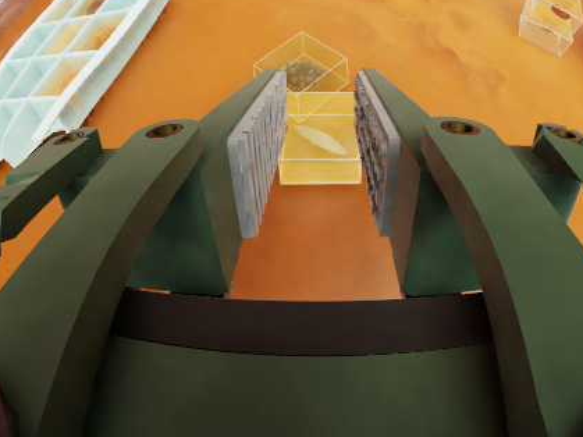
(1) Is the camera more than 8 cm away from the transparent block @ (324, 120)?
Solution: yes
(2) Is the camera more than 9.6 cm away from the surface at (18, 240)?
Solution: yes
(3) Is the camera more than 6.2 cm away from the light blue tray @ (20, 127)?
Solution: yes
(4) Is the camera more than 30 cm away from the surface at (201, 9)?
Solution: no
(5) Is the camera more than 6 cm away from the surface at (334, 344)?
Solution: no
